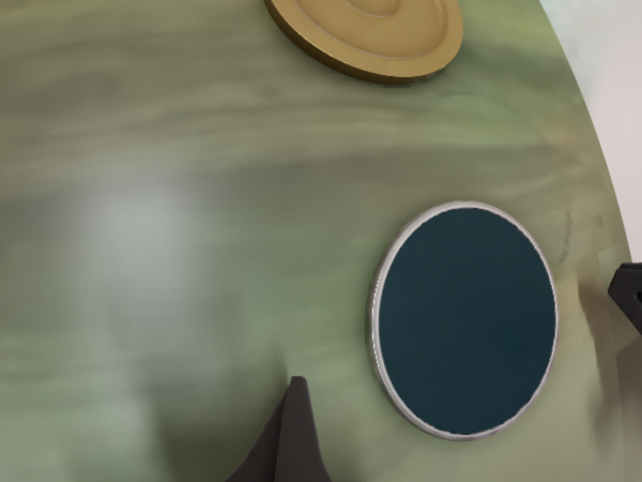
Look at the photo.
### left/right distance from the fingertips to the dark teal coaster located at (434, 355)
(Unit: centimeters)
4.8 cm right

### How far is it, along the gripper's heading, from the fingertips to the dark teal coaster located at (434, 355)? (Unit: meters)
about 0.044 m

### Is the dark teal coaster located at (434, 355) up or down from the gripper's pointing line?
down

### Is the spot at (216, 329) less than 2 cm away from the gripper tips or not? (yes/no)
no

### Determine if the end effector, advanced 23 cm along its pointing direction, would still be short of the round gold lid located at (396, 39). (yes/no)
no

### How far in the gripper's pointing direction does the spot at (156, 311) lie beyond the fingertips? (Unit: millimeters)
about 31 mm

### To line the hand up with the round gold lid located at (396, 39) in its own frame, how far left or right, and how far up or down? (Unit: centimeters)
3.7 cm right, 7.7 cm up

